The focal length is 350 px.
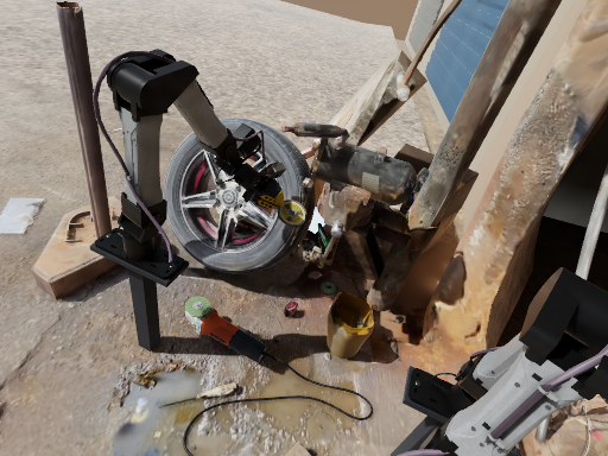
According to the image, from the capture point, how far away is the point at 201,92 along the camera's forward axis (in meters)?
0.690

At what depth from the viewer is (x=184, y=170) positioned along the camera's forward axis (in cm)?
119.4

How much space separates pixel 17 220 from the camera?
1287 millimetres

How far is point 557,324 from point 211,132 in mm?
685

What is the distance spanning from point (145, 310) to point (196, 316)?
0.171m

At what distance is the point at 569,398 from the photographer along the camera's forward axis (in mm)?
344

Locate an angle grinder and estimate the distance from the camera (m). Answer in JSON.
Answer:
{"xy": [220, 329], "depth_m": 1.049}

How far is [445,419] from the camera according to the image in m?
0.652

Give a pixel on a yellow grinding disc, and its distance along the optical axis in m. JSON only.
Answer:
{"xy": [289, 204], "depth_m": 0.937}

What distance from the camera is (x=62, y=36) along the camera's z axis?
745mm

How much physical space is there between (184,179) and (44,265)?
48.9cm

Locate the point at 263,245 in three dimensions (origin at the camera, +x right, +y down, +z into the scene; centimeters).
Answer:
(-13.3, 5.6, 113.5)

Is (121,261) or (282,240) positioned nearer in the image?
(121,261)

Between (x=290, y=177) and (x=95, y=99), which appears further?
(x=290, y=177)

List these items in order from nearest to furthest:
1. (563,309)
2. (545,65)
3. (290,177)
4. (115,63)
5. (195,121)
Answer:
(563,309) → (115,63) → (195,121) → (290,177) → (545,65)

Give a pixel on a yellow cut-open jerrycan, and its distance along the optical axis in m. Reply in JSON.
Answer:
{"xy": [349, 309], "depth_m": 1.155}

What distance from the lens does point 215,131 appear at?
76.6cm

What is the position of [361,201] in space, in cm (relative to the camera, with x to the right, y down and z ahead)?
(13.5, -6.3, 81.8)

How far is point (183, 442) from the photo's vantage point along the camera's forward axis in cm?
84.9

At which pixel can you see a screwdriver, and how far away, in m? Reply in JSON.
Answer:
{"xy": [221, 392], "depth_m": 0.946}

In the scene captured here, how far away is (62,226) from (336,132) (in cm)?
101.3

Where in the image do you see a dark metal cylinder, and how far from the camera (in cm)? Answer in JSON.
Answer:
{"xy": [388, 172], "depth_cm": 81.1}
